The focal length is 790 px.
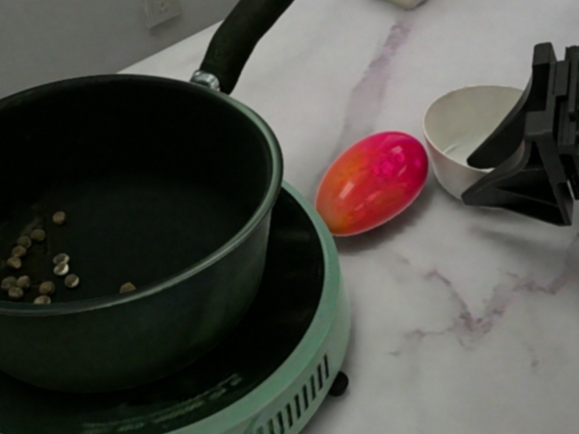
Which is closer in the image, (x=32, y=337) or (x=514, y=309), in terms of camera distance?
(x=32, y=337)

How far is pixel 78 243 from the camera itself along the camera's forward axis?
0.516 m

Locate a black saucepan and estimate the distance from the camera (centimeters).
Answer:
(102, 158), 54.0 centimeters

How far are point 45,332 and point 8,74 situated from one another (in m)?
1.240

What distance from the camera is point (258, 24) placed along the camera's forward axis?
0.521 meters

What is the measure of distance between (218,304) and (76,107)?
18.3 cm

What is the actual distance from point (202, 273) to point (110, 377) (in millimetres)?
79

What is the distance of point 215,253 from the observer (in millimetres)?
385

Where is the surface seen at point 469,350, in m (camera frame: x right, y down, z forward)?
(0.119, 0.089, 0.526)

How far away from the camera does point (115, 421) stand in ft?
1.377

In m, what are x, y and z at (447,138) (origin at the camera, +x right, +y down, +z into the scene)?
(0.135, -0.067, 0.675)

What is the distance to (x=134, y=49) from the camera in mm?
1700

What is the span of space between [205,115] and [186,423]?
0.629 ft

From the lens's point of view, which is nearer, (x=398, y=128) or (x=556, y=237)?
(x=556, y=237)

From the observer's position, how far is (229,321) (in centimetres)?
43.5

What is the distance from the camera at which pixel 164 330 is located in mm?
397

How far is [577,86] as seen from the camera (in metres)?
0.486

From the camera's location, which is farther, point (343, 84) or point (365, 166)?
point (343, 84)
